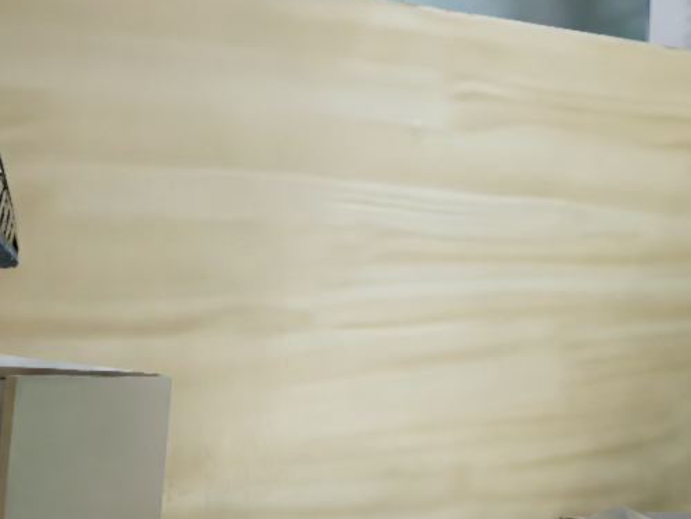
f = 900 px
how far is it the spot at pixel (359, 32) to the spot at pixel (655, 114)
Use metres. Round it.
Approximately 0.17 m.
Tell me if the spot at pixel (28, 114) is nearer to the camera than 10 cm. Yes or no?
No
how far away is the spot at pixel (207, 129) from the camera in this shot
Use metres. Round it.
Maybe 0.33 m.
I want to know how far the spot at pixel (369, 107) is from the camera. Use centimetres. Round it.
I'd estimate 36 cm.
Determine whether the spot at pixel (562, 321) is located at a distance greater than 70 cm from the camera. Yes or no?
No
